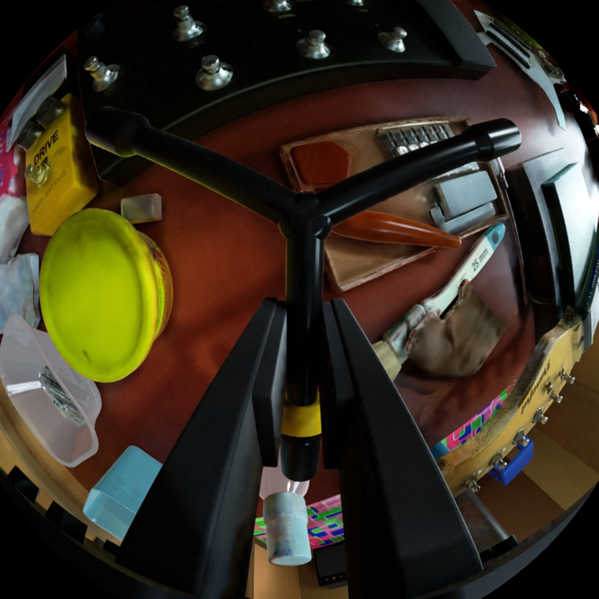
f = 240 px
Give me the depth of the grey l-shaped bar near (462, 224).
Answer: 140 millimetres
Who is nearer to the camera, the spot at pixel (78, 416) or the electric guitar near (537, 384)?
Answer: the electric guitar near (537, 384)
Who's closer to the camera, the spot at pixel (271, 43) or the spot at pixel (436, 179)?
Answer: the spot at pixel (271, 43)
